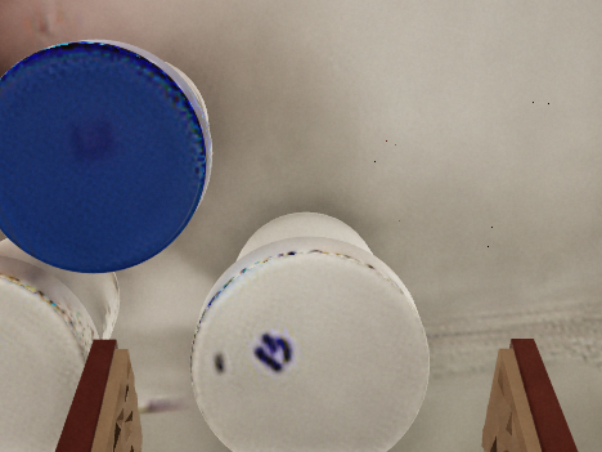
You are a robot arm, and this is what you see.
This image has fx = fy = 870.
Does the spot at pixel (369, 404) fall at a range of less than 3 inches from the camera?
no
For this image, determine the depth of the spot at pixel (503, 259). Report lengths in inches. Round it.
roughly 8 inches
How far does the spot at pixel (48, 298) lie from the point of view of this shot? Report lengths in inches. Round it.
roughly 6 inches
For this image, determine the depth of the spot at pixel (417, 370). Report lengths in inches. Round it.
roughly 6 inches
